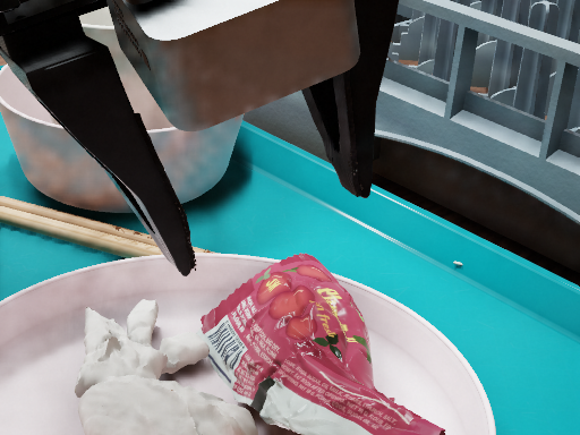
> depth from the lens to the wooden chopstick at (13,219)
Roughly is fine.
The distance from the camera to the wooden chopstick at (13,219) is 49 cm.
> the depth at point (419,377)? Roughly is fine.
The photo places point (419,377) at a depth of 40 cm.
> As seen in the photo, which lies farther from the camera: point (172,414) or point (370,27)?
For point (172,414) versus point (370,27), the deeper object is point (172,414).
